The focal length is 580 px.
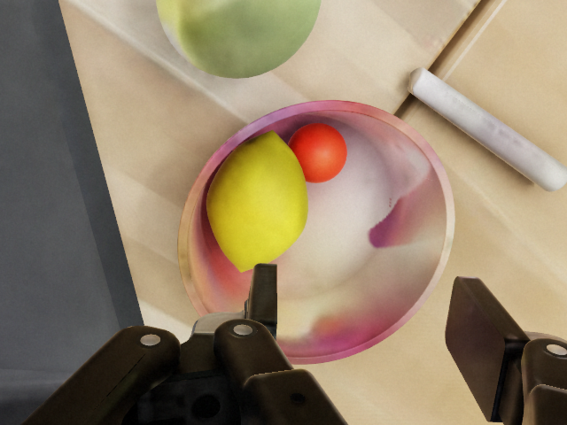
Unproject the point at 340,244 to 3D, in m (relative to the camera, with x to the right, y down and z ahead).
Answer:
(0.030, 0.017, 0.305)

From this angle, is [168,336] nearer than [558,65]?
Yes

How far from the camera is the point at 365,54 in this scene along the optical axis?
277 mm

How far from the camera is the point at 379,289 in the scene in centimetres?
28.8

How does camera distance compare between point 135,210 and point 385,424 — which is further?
point 385,424

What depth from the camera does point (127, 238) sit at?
0.928ft

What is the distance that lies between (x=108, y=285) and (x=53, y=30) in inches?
4.81

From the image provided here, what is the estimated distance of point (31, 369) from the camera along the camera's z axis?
29.3cm

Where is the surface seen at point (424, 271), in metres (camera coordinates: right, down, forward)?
(0.065, 0.027, 0.270)

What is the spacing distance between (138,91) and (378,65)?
11.4 centimetres

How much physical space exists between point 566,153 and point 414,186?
0.339 ft

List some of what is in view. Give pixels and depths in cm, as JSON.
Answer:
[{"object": "lemon", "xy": [251, 212], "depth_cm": 24.5}, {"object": "red ball", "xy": [328, 154], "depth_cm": 25.6}]

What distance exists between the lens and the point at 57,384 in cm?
29.6

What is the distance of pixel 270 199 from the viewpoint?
245 mm

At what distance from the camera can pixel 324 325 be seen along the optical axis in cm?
28.5

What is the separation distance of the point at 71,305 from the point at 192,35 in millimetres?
155

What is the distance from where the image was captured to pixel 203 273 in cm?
26.4

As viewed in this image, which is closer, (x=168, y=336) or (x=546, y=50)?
(x=168, y=336)
